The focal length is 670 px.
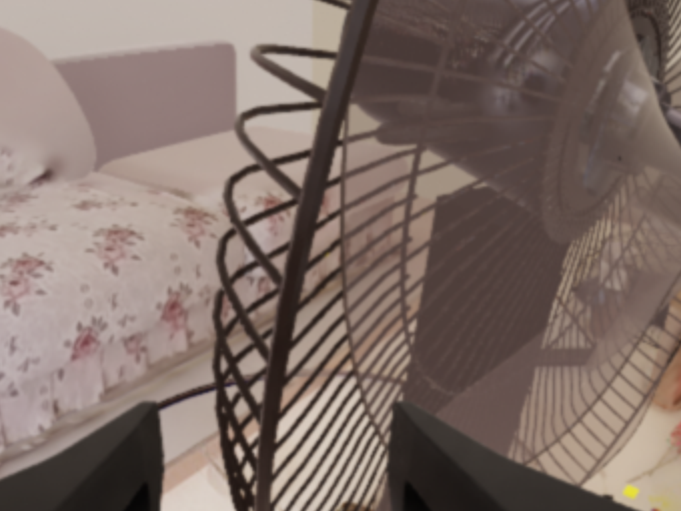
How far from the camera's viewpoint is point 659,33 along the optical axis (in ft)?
0.943

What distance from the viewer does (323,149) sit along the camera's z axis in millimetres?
77

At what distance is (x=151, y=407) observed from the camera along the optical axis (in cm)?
10.0

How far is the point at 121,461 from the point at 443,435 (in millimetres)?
43

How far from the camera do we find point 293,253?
8.3 cm

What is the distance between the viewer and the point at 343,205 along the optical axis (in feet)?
0.385

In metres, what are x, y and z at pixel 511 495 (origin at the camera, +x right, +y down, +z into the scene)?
(0.018, 0.024, 0.064)

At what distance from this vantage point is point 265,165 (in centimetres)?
9.1

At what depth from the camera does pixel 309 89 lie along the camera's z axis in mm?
81

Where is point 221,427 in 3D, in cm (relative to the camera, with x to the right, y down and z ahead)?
(-2.4, 3.5, 13.2)

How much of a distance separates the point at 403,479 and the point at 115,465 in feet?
0.148

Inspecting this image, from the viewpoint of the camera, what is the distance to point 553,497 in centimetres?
6.3

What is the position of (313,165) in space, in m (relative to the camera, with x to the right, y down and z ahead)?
(-0.003, -0.011, 0.078)

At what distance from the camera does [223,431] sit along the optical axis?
131mm
